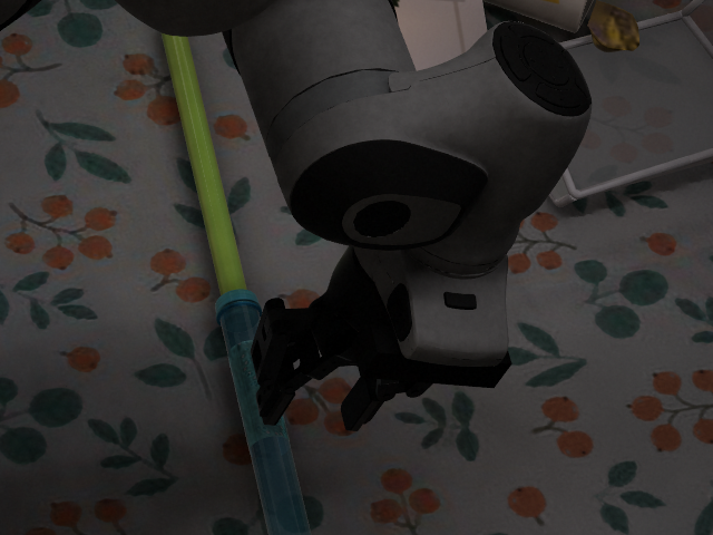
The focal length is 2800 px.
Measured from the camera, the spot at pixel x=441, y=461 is 190 cm away.
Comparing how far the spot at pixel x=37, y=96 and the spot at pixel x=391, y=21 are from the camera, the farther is the spot at pixel x=37, y=96.
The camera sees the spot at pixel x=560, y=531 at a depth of 188 cm.
